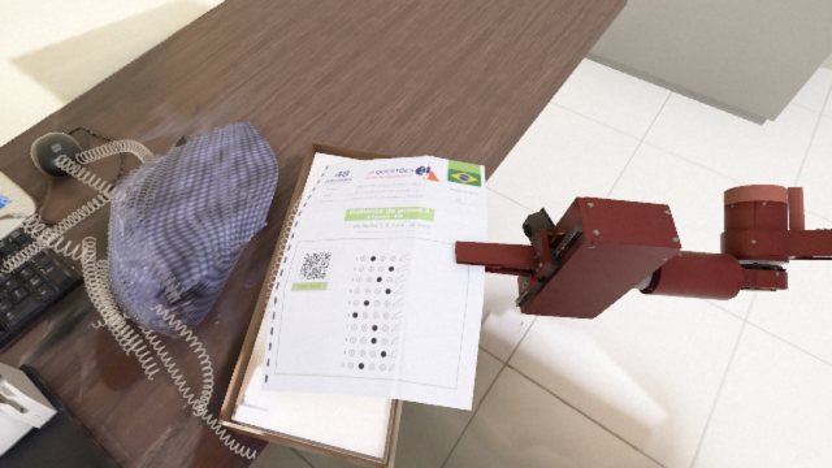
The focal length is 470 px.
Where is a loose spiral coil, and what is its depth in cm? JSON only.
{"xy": [133, 148], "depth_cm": 57.8}
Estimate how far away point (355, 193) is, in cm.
50.5
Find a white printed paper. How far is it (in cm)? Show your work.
Pixel: (346, 315)
Edges: (274, 266), (483, 286)
Apparent span = sqrt((483 - 274)^2 + (286 - 266)^2) = 210 px
Physical span ≈ 20.6 cm
Depth = focal length * physical span / apparent span = 470 * 20.6 / 210 = 46.1 cm
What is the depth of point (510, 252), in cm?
44.1
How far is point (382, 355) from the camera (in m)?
0.406
